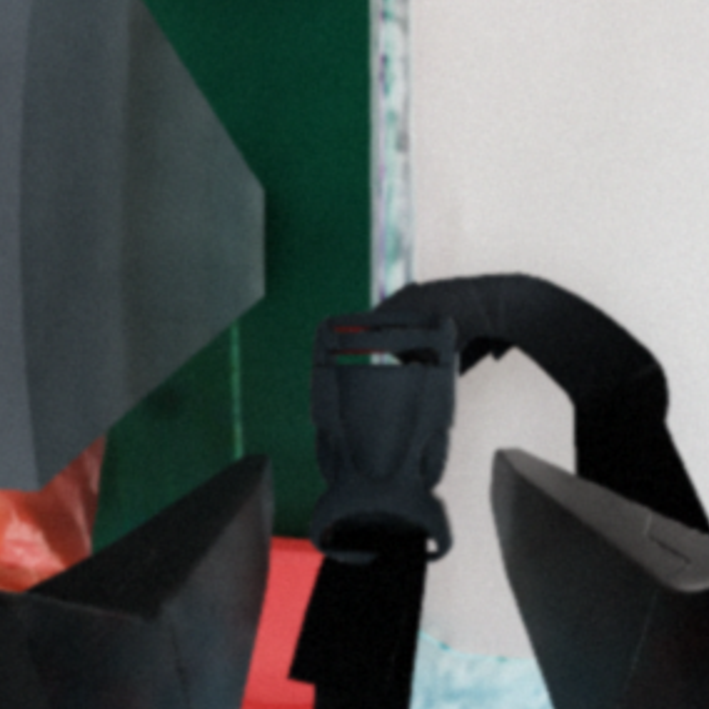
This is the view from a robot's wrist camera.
What is the true 3D distance from the strapped black buckle at <370, 443> to the spot at pixel <258, 33>?
32.9in
How far away does the strapped black buckle at <370, 443> sit from the point where this was shot?
4.3in
Compute the depth of the spot at pixel <647, 298> in camera coordinates.
4.9in
Which is closer: the spot at pixel <605, 353>, the spot at pixel <258, 33>?
the spot at pixel <605, 353>
The spot at pixel <685, 43>: more than 9in from the lens or not?
no
So how far away from us is the spot at pixel <465, 360> in this picture?
4.6in
